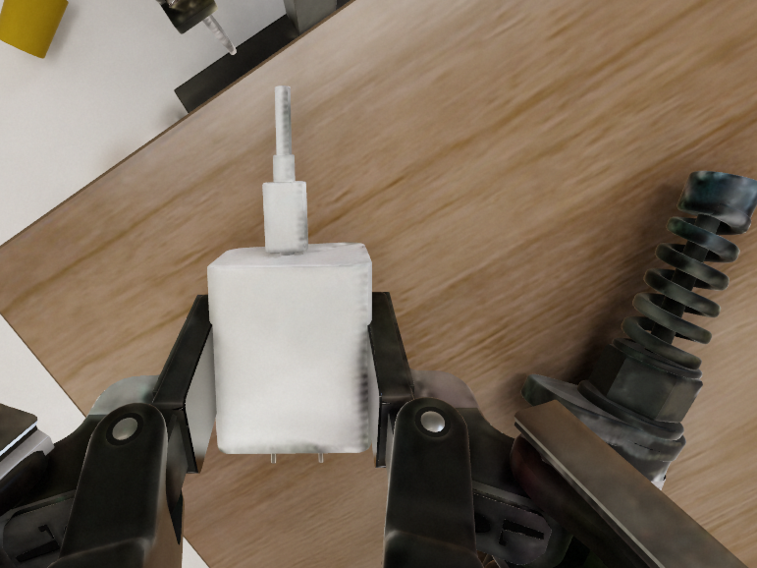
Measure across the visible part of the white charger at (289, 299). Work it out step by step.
Actual size ≈ 8.8 cm
Endpoints: (289, 87), (289, 452)
Apparent size = 452 − 87 = 365 px
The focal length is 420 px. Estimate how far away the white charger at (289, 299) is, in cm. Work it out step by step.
Depth = focal length × actual size ÷ apparent size = 420 × 8.8 ÷ 365 = 10.1 cm
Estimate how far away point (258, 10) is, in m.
0.80
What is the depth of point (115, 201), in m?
0.15
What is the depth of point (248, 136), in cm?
15.0
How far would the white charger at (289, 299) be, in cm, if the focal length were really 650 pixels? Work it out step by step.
Depth = focal length × actual size ÷ apparent size = 650 × 8.8 ÷ 365 = 15.7 cm
